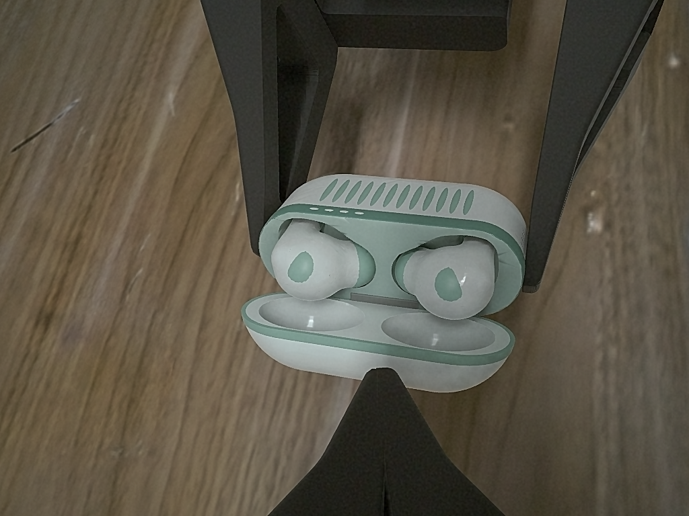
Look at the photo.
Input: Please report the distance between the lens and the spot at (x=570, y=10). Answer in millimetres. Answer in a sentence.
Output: The spot at (x=570, y=10) appears at a camera distance of 134 millimeters.
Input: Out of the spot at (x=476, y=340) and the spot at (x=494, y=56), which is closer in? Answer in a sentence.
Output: The nearer to the camera, of the spot at (x=476, y=340) and the spot at (x=494, y=56), is the spot at (x=476, y=340).
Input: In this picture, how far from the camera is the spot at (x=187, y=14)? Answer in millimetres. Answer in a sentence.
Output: In camera coordinates, the spot at (x=187, y=14) has a depth of 324 millimeters.
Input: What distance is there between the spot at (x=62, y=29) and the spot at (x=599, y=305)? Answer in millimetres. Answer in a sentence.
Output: In the real scene, the spot at (x=62, y=29) and the spot at (x=599, y=305) are separated by 282 millimeters, point to point.
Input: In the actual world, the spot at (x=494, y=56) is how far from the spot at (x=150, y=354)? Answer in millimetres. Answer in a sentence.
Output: Going straight from the spot at (x=494, y=56) to the spot at (x=150, y=354) covers 181 millimeters.
